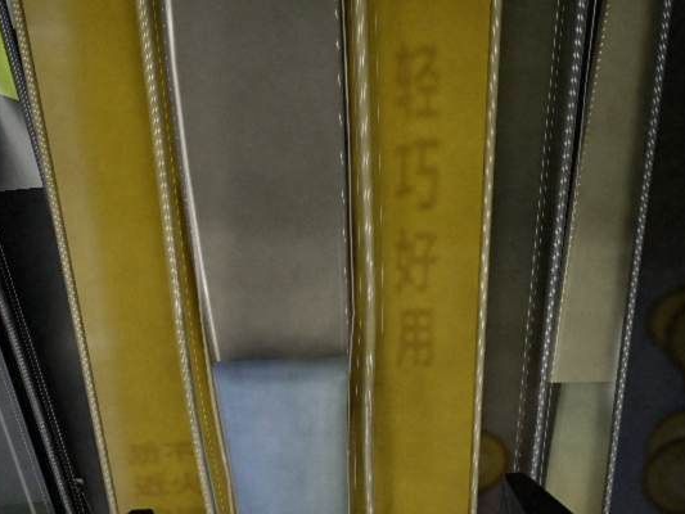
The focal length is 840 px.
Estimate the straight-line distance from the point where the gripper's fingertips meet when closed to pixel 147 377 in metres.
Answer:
0.043

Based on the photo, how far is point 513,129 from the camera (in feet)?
0.406

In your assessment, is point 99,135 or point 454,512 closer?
point 99,135

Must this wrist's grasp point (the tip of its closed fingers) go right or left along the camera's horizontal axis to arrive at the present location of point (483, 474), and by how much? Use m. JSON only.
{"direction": "right", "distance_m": 0.027}

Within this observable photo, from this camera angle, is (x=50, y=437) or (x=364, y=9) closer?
(x=364, y=9)

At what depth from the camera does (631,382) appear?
0.136 meters

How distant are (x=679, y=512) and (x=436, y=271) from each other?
2.46 inches

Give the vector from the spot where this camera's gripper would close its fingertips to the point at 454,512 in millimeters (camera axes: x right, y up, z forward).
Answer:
(22, -10, 40)

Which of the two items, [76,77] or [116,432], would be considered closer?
[76,77]

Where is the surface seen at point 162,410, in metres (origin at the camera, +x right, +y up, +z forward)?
(-0.030, -0.026, 0.142)

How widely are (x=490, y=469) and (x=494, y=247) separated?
4.4 centimetres

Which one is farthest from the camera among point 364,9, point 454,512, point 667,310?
point 454,512

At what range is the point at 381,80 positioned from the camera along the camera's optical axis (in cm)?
11.8

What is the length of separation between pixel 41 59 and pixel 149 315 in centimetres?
4.2

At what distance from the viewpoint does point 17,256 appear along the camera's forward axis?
131mm

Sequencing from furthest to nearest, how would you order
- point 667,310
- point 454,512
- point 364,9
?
point 454,512
point 667,310
point 364,9

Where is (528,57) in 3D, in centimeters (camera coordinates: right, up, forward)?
(2.6, 2.8, 11.9)

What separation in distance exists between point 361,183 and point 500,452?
0.060m

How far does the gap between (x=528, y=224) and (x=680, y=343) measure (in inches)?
1.20

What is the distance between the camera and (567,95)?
0.118 m

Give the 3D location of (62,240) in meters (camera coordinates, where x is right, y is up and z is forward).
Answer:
(-0.042, 0.002, 0.127)

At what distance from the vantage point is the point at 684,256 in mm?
125

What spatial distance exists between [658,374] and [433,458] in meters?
0.040

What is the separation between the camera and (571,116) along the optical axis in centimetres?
11.9

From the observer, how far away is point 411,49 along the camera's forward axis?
11.6 cm

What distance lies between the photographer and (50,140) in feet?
0.397
